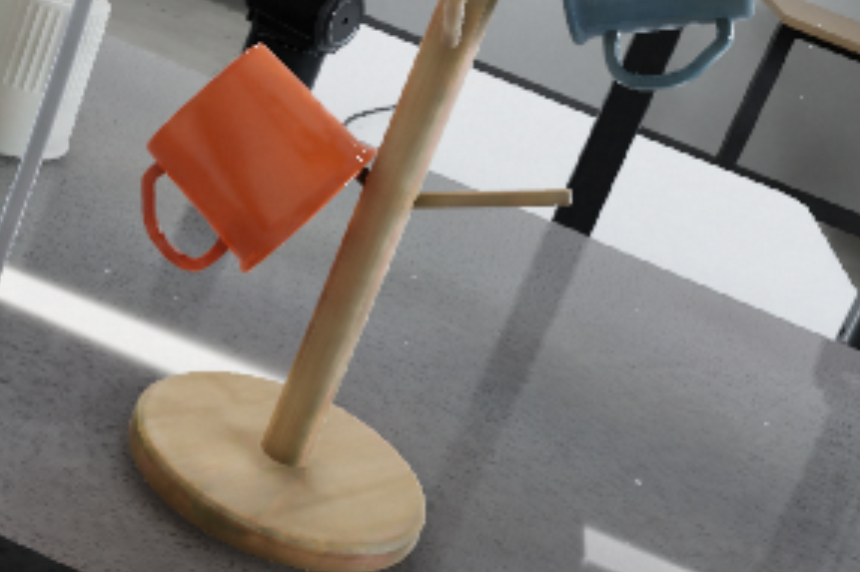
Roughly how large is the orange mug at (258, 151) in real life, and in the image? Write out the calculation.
True size ≈ 9.0 cm
Opposite edges: (159, 251), (314, 96)
Size in pixels = √((314 - 159)² + (251 - 96)²) = 219 px
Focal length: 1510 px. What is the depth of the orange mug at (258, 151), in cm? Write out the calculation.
Distance from the camera = focal length · true size / size in pixels = 1510 · 9.0 / 219 = 62.1 cm
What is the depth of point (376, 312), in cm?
85.3
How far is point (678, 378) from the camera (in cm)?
93.1
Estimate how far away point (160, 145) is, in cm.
59.7
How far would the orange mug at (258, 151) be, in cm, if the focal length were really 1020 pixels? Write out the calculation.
Distance from the camera = focal length · true size / size in pixels = 1020 · 9.0 / 219 = 41.9 cm
